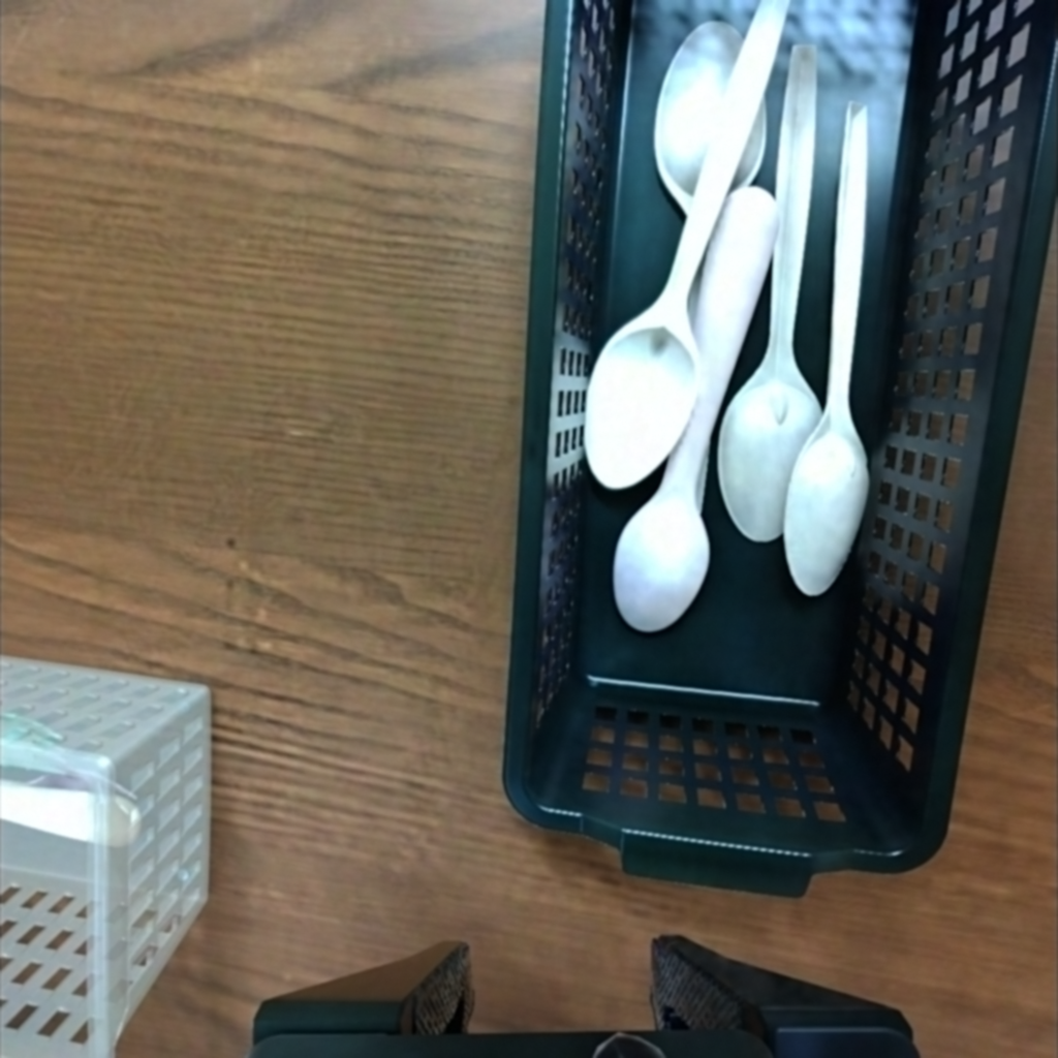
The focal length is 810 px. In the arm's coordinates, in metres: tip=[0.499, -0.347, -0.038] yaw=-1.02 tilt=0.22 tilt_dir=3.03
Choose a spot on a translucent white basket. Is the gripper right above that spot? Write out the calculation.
Translucent white basket: at (141, 872)
Where the gripper would land: (581, 825)
Error right in the image ≈ -0.206 m
Error up in the image ≈ -0.091 m
Image right, in the arm's axes = (cos(yaw), sin(yaw)) = (cos(-1.02), sin(-1.02)) = (0.523, -0.852)
Image up, in the arm's axes = (-sin(yaw), cos(yaw)) = (0.852, 0.523)
Move = error right × image right + error up × image up = -0.206 × (0.523, -0.852) + (-0.091) × (0.852, 0.523) = (-0.185, 0.128) m
New position = tip + move = (0.499, -0.347) + (-0.185, 0.128) = (0.314, -0.219) m
Distance to move = √((-0.185)² + 0.128²) = 0.225 m
Lined up (within 0.02 m)? 0.225 ≥ 0.02, so no
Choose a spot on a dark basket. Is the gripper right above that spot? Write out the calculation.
Dark basket: at (737, 625)
Where the gripper would land: (581, 825)
Error right in the image ≈ 0.052 m
Error up in the image ≈ 0.039 m
Image right, in the arm's axes = (cos(yaw), sin(yaw)) = (cos(-1.02), sin(-1.02)) = (0.523, -0.852)
Image up, in the arm's axes = (-sin(yaw), cos(yaw)) = (0.852, 0.523)
Move = error right × image right + error up × image up = 0.052 × (0.523, -0.852) + 0.039 × (0.852, 0.523) = (0.060, -0.024) m
New position = tip + move = (0.499, -0.347) + (0.060, -0.024) = (0.559, -0.371) m
Distance to move = √(0.060² + (-0.024)²) = 0.065 m
Lined up (within 0.02 m)? 0.065 ≥ 0.02, so no
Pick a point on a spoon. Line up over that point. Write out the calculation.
Spoon: at (754, 484)
Where the gripper would land: (581, 825)
Error right in the image ≈ 0.055 m
Error up in the image ≈ 0.095 m
Image right, in the arm's axes = (cos(yaw), sin(yaw)) = (cos(-1.02), sin(-1.02)) = (0.523, -0.852)
Image up, in the arm's axes = (-sin(yaw), cos(yaw)) = (0.852, 0.523)
Move = error right × image right + error up × image up = 0.055 × (0.523, -0.852) + 0.095 × (0.852, 0.523) = (0.110, 0.003) m
New position = tip + move = (0.499, -0.347) + (0.110, 0.003) = (0.609, -0.344) m
Distance to move = √(0.110² + 0.003²) = 0.110 m
Already lined up (within 0.02 m)? 0.110 ≥ 0.02, so no
